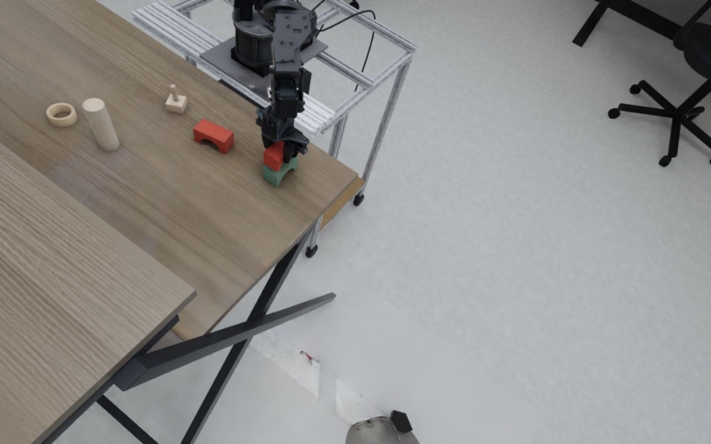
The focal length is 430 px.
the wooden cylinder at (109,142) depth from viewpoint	70 cm
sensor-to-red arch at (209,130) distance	75 cm
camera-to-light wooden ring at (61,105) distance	73 cm
